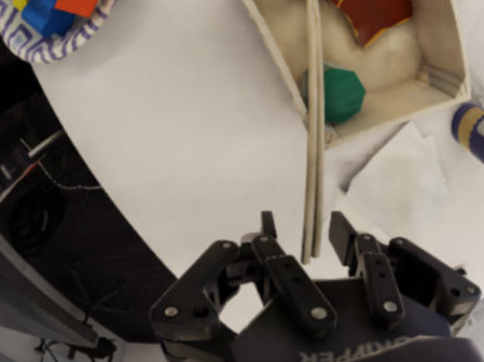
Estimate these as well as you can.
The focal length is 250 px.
the point at column 274, row 29 relative offset (hand frame) = 1.7 centimeters left, 13.9 centimeters up, 4.3 centimeters forward
lateral correction for the point at column 436, row 214 = 17.3 centimeters right
TCP approach offset of the point at column 436, row 214 = 5.8 centimeters
